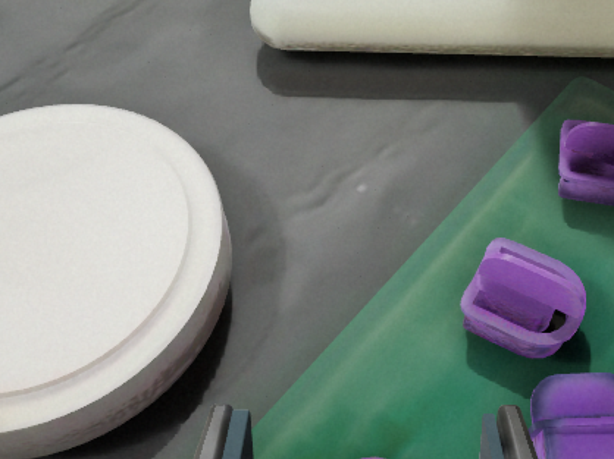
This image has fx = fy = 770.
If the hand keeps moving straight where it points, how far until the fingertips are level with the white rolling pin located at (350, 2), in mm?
144
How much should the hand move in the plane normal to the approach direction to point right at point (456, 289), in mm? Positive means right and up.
25, -11
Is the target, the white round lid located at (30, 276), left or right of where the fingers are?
left
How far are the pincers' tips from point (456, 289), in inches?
3.0
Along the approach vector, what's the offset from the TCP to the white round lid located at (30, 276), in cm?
5.9
